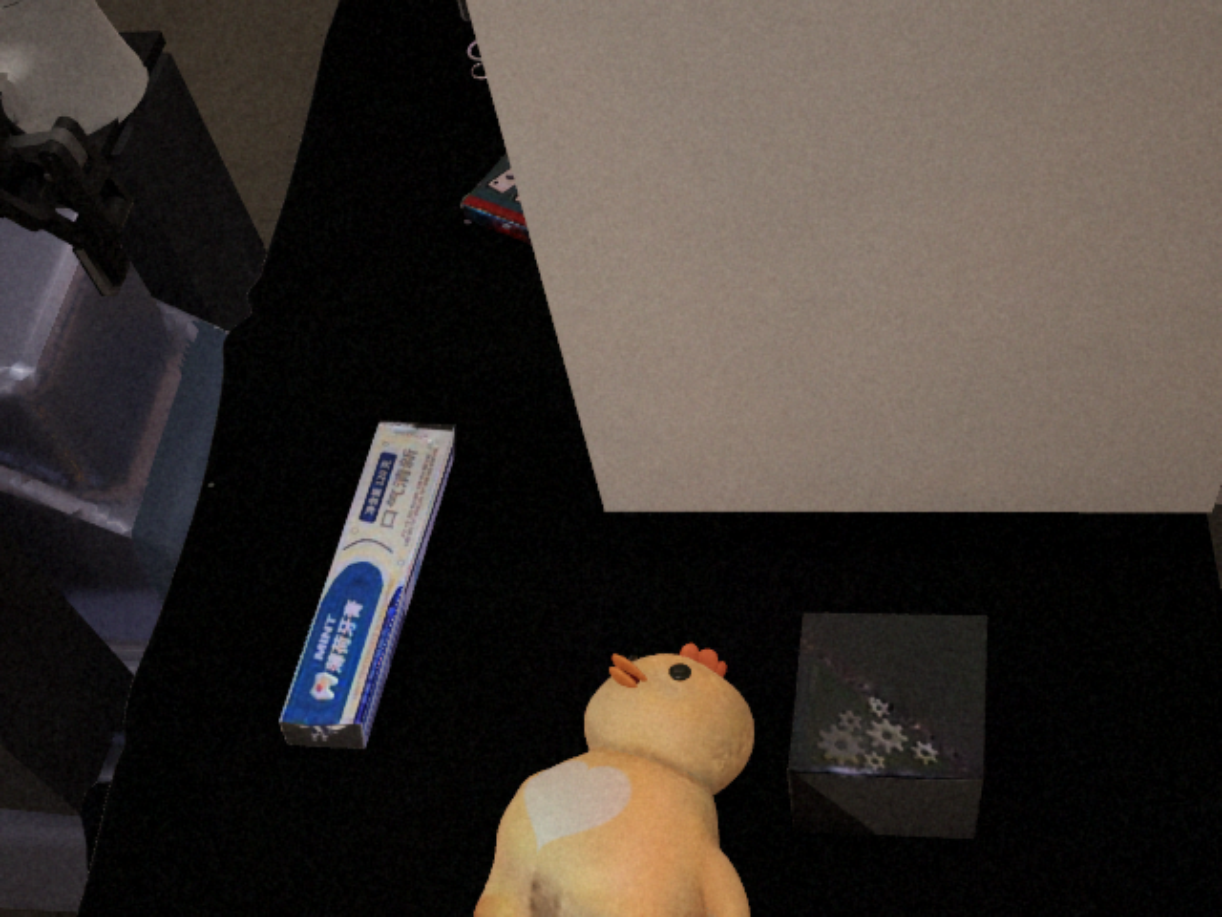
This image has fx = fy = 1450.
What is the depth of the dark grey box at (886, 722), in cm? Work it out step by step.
Real size: about 12.9 cm
Opposite edges: (884, 834), (889, 613)
Size in pixels = sqrt((889 - 884)^2 + (834 - 613)^2) = 221 px
Distance from the camera = focal length * real size / size in pixels = 1450 * 12.9 / 221 = 84.6 cm
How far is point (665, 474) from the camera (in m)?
0.90
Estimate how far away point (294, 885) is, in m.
0.89
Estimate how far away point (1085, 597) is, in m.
0.92
